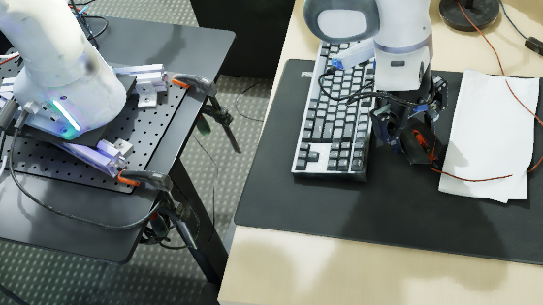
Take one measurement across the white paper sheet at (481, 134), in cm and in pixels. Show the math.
Real span ≈ 14.4 cm
Endpoints: (450, 130), (533, 141)
Span in the image = √((533 − 450)² + (141 − 130)²) = 84 px
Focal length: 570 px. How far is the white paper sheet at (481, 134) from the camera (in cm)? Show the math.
Distance = focal length × real span / span in the image = 570 × 14.4 / 84 = 97.7 cm
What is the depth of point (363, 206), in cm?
96.7
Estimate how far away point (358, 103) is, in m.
1.057
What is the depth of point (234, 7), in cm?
192.2
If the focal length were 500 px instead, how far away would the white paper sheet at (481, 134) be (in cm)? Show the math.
Distance = focal length × real span / span in the image = 500 × 14.4 / 84 = 85.7 cm
